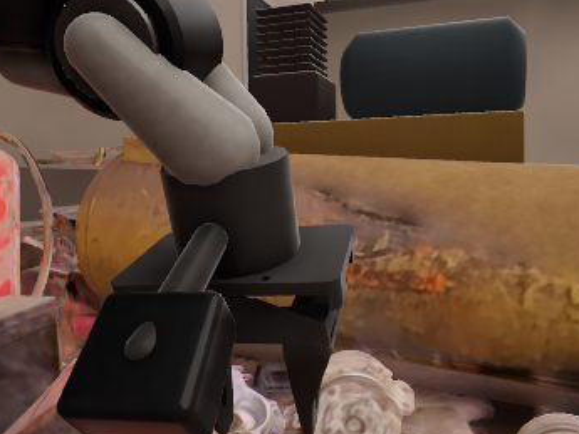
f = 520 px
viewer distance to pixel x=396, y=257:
635 millimetres.
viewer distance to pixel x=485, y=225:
609 millimetres.
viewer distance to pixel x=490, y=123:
702 millimetres.
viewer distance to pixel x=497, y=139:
701 millimetres.
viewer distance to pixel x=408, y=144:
745 millimetres.
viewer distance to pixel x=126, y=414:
143 millimetres.
